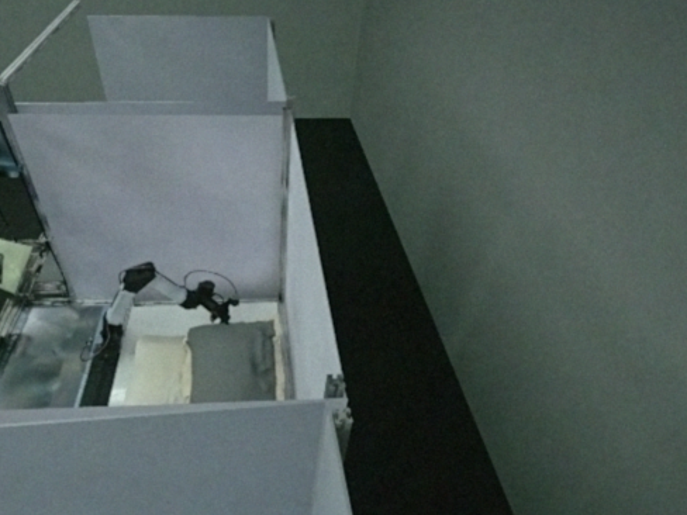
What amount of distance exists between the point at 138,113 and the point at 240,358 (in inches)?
39.69

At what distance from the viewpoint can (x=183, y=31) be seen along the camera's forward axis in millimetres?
2740

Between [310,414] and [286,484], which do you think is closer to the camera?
[310,414]

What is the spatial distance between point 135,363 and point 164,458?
1.119 meters

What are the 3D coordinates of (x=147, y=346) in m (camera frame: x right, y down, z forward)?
(-0.847, 0.392, 1.891)

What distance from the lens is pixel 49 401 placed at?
170.5 centimetres

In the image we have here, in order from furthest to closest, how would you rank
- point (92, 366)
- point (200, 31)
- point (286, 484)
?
point (200, 31) > point (92, 366) > point (286, 484)

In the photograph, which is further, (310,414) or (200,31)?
(200,31)

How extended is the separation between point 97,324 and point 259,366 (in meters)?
0.868

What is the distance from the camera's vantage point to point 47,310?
2070mm

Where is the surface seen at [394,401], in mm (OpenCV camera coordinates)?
(281, 890, 2827)

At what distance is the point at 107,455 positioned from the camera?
79.9 cm

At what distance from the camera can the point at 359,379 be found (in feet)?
9.596

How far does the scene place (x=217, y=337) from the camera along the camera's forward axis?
1793 millimetres

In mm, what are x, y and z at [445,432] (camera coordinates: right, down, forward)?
(554, 1022, 2706)

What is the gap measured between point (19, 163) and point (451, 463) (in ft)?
8.224

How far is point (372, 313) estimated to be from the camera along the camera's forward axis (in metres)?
3.398

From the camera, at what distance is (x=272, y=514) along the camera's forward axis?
1.081 m

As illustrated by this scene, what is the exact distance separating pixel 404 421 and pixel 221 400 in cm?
144.5

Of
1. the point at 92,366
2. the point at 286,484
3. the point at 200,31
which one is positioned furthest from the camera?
the point at 200,31

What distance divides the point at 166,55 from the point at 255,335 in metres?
1.908

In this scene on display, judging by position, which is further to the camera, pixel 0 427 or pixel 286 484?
pixel 286 484

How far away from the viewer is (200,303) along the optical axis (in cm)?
197.0
